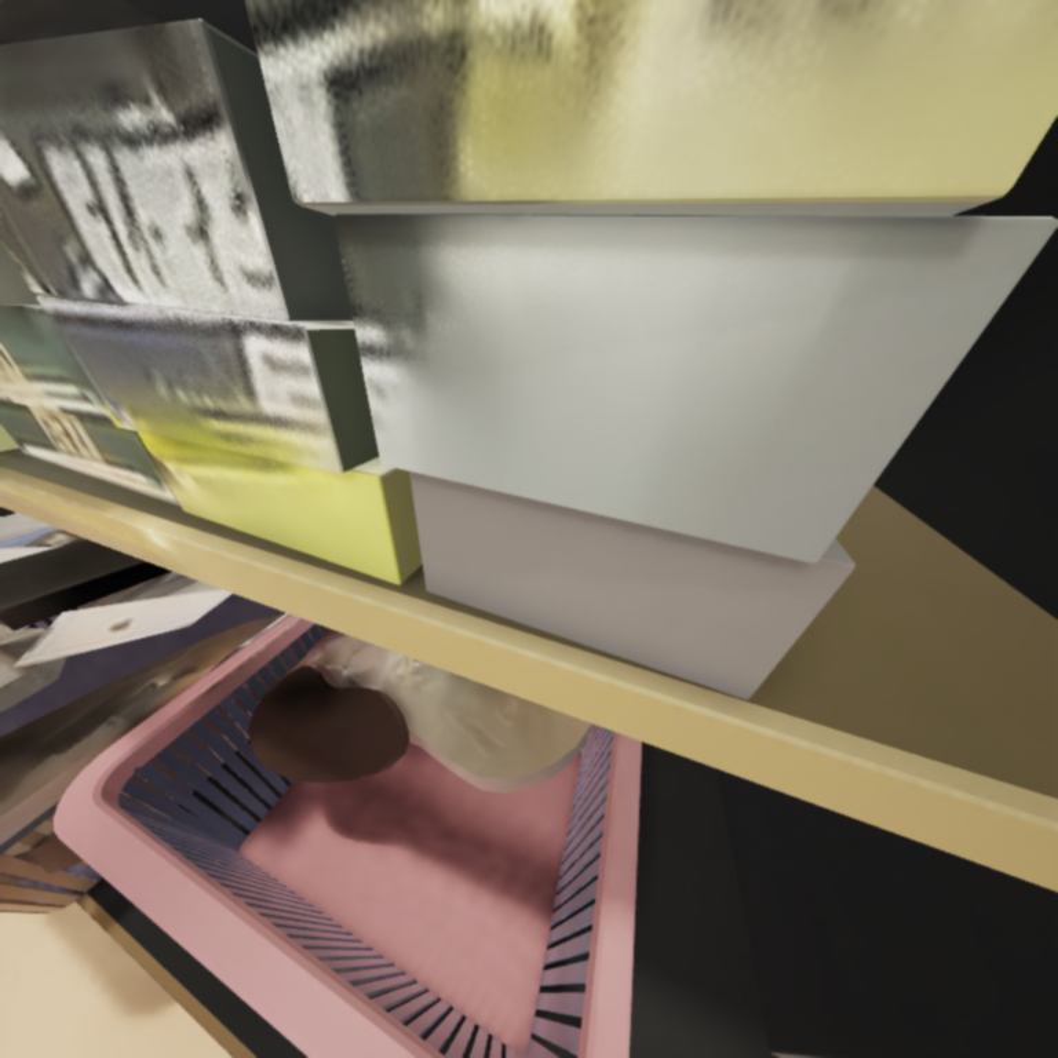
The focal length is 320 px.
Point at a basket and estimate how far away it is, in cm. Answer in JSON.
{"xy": [402, 860], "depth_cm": 25.3}
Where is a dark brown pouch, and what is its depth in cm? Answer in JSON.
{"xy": [356, 726], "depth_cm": 21.1}
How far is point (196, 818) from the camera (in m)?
0.22
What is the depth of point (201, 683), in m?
0.22
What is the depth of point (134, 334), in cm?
6.4
